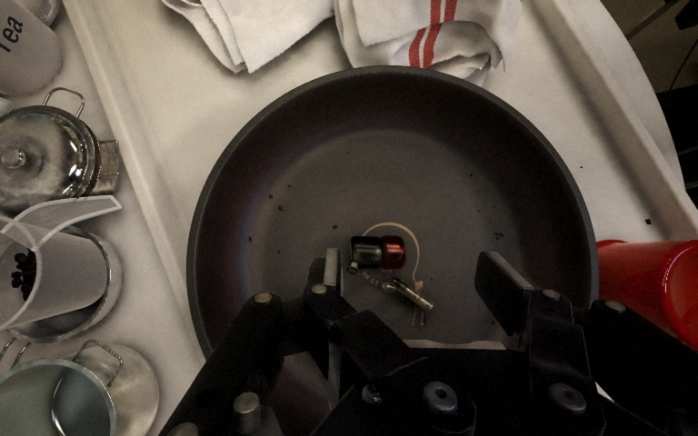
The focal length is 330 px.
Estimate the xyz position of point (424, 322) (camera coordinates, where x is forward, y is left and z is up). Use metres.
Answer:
(0.273, -0.063, -0.087)

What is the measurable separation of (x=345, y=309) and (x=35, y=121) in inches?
12.68

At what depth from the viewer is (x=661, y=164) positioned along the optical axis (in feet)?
0.977

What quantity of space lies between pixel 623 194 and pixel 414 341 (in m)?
0.340

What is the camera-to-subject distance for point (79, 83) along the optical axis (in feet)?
1.076

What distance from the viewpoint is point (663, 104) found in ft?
2.745

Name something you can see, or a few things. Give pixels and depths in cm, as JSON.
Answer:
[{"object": "round metal cookware", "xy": [90, 158], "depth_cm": 27.3}]

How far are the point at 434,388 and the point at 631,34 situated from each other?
0.557m

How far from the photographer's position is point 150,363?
290mm

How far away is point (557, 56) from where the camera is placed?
13.38 inches

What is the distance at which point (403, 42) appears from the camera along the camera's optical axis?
292 mm

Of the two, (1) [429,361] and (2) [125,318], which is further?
(2) [125,318]

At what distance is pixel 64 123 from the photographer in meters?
0.274

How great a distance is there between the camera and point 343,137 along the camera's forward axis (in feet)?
1.033

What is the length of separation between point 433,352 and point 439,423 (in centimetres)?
3.0

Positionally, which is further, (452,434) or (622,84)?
(622,84)

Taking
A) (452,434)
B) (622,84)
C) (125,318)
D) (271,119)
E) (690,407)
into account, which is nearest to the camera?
(452,434)

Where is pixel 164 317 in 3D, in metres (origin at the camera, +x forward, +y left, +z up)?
(0.296, 0.167, -0.090)
